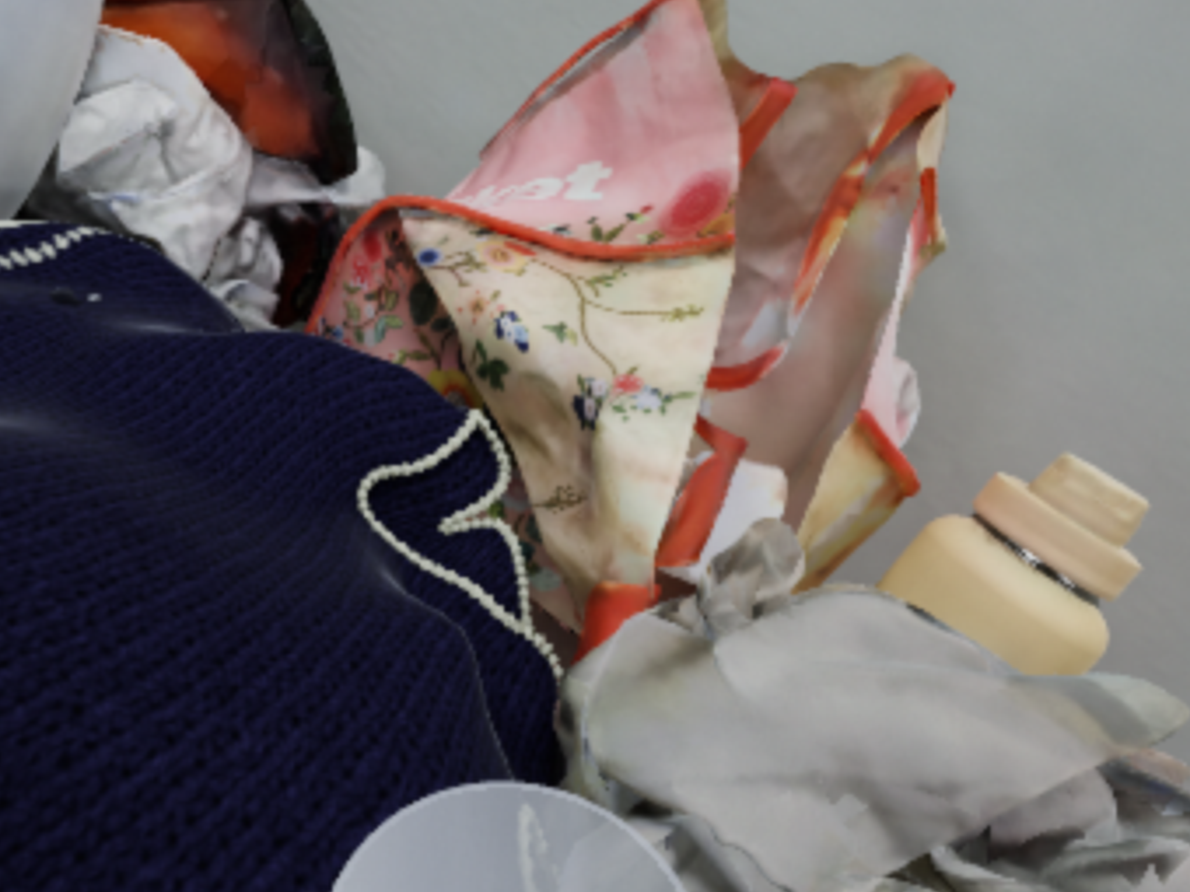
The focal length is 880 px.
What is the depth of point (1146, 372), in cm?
65.9
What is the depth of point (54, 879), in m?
0.216
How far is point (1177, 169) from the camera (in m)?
0.642
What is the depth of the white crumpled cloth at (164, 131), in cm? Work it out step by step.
Physical span ≈ 11.0 cm
Endpoints: (109, 209), (200, 83)
Apparent span = √((200 - 109)² + (209 - 83)²) = 155 px
Distance from the camera = focal length · physical span / apparent span = 880 · 11.0 / 155 = 62.5 cm
